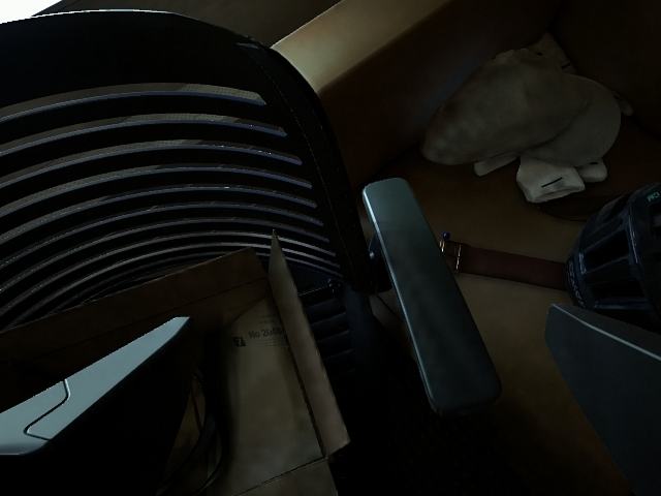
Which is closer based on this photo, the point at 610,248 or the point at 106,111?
the point at 106,111

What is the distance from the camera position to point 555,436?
59.2cm

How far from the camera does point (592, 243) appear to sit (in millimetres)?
558

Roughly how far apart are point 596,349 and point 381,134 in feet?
2.01

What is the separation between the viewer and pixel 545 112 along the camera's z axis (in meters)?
0.65

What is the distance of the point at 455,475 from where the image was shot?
0.98 meters

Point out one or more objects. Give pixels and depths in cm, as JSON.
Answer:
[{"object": "black office chair", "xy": [31, 70], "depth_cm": 33.8}, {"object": "grey cap", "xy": [471, 122], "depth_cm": 63.7}, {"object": "dark strap", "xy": [216, 412], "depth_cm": 58.4}, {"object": "belt", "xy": [510, 265], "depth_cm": 64.4}]

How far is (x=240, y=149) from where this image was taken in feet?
1.26

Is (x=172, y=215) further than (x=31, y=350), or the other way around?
(x=31, y=350)

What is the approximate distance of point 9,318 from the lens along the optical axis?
49.1cm

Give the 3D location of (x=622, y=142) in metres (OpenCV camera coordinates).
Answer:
(0.466, -0.169, 0.731)

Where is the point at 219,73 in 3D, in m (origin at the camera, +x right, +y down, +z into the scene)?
(-0.081, -0.126, 0.332)

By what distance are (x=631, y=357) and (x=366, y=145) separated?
1.993 ft

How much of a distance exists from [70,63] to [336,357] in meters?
0.46

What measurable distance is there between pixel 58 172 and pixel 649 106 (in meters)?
0.85

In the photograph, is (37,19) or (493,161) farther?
(493,161)

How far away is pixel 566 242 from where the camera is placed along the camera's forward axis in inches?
25.79

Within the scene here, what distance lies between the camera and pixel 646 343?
85 millimetres
